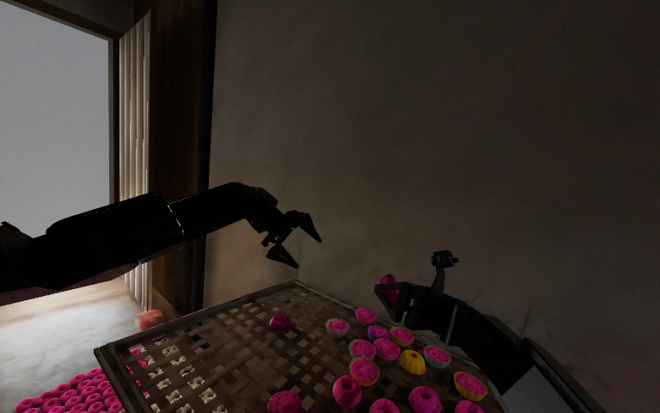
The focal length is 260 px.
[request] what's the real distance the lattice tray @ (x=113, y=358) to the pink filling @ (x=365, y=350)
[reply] Around 53.3 cm.
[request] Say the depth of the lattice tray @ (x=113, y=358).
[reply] Somewhere near 52.8 cm.
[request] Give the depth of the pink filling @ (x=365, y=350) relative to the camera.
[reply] I'd say 60.9 cm.
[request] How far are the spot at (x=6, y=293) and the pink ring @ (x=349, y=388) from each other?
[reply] Around 52.8 cm, point to point.
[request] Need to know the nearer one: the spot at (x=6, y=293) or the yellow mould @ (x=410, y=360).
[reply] The spot at (x=6, y=293) is closest.
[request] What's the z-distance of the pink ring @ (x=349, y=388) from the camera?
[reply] Its depth is about 51.7 cm.
